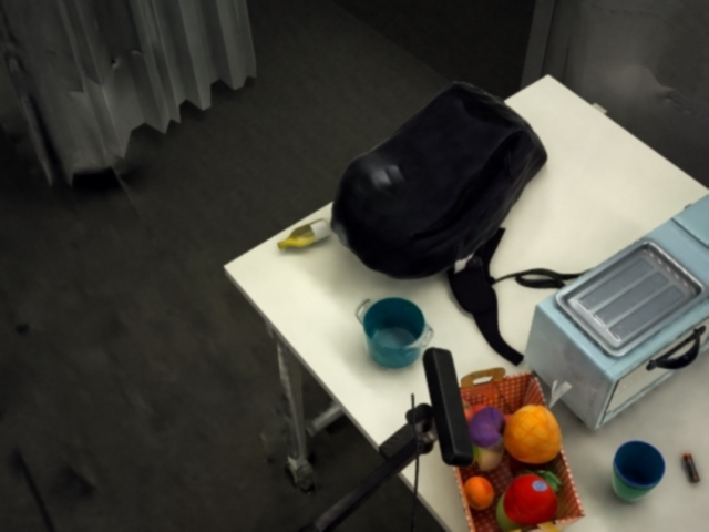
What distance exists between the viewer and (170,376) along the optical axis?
2.603 m

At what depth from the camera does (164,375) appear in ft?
8.549

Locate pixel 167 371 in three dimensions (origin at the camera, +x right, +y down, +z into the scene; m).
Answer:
(-0.530, 0.301, 2.612)

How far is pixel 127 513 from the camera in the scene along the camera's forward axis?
7.732ft

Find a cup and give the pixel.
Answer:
(648, 466)

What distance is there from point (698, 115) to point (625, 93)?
0.734 feet

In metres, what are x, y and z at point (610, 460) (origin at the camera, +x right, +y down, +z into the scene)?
(0.439, 0.332, 1.572)

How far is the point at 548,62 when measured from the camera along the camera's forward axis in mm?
2685

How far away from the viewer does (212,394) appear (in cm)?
256.2

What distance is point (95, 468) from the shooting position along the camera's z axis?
7.998 ft

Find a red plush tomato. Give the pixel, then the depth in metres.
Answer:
(537, 502), 1.391 metres

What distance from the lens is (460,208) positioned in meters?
1.717

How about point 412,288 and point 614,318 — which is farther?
point 412,288

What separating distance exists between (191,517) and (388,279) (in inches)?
36.89

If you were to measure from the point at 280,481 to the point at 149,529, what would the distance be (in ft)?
1.153

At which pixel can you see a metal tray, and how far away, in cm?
(623, 295), 153.6 cm

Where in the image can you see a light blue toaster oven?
(687, 336)

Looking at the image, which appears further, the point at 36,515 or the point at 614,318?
the point at 36,515

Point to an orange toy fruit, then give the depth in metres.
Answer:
[535, 438], 1.432 metres

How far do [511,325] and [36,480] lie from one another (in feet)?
4.586

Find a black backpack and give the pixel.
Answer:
[445,178]

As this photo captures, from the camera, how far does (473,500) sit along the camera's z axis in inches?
58.32
